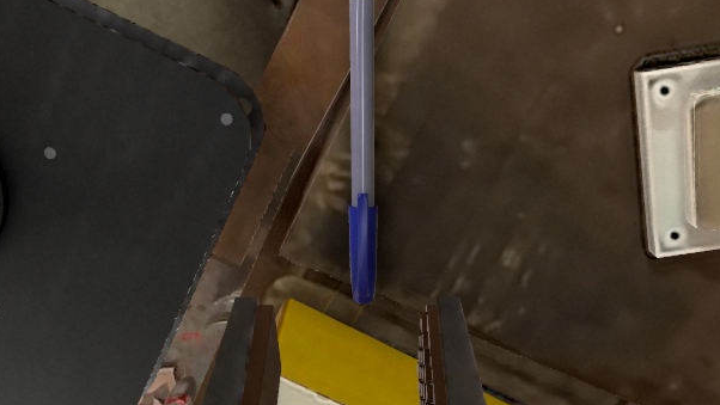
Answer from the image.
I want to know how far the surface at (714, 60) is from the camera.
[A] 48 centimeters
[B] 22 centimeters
B
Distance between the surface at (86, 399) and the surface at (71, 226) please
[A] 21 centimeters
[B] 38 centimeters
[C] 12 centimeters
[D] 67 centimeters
A
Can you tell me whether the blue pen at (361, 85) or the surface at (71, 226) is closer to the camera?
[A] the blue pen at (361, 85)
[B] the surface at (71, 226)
A
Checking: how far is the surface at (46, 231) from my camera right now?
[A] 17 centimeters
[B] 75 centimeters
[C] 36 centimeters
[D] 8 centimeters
B
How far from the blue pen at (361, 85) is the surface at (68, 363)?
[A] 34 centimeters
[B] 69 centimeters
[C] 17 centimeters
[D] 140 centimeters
B
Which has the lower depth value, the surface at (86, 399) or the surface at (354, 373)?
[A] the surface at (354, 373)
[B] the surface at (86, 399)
A
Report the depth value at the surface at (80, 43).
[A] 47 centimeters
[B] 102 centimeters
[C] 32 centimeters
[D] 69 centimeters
D
